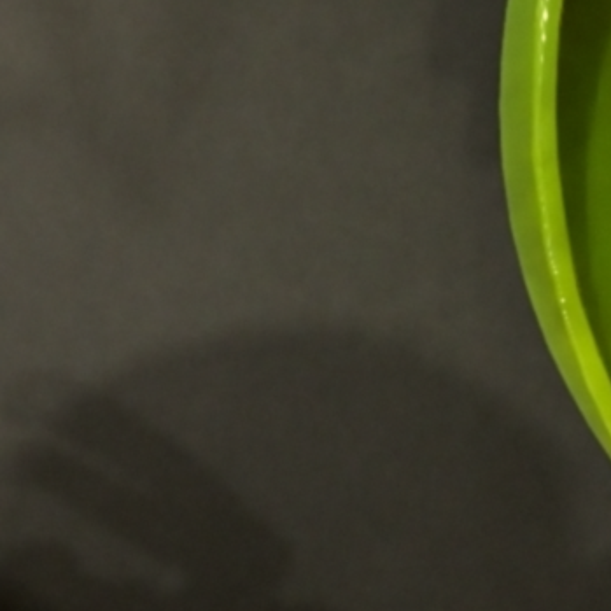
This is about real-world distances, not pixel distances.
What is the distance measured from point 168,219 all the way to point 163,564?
0.072 meters

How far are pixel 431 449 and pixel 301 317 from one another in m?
0.039

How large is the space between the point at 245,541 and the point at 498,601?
56mm

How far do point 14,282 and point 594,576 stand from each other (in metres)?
0.137

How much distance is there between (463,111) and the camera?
0.254 metres

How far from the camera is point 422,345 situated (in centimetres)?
26.1

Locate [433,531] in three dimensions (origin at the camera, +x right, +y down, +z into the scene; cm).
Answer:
(2.7, 4.8, 26.8)

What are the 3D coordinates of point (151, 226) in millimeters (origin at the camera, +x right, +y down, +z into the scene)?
(-30, -15, 254)

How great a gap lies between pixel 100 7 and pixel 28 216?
0.042m

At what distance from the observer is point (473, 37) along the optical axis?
25.2 centimetres

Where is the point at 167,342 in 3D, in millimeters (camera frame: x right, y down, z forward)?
(-28, 7, 258)

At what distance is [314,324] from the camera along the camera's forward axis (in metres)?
0.259

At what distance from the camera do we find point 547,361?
26.4 cm

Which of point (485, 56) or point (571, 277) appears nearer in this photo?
point (571, 277)

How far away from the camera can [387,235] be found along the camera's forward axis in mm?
257

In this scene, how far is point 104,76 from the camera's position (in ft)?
0.816

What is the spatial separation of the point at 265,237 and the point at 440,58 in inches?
1.95

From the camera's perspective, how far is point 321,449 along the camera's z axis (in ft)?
0.864

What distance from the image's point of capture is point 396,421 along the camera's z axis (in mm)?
264
